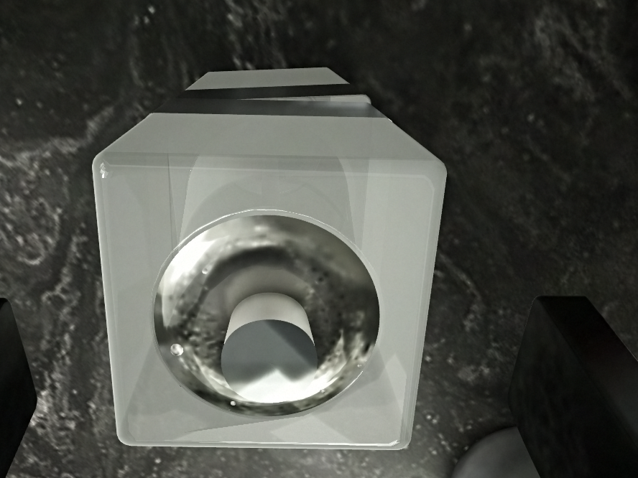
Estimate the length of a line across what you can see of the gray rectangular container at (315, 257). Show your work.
True span ~ 4.4 cm
Opposite edges: (99, 254), (435, 260)
Apparent span = sqrt((435 - 99)**2 + (260 - 254)**2) = 336 px
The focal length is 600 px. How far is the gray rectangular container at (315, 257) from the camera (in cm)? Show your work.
Depth = focal length * true span / apparent span = 600 * 4.4 / 336 = 7.9 cm
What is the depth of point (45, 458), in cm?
28.0
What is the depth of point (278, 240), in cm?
7.6
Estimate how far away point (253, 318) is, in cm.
7.1
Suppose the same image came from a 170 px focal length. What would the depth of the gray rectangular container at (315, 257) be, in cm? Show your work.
Depth = focal length * true span / apparent span = 170 * 4.4 / 336 = 2.2 cm
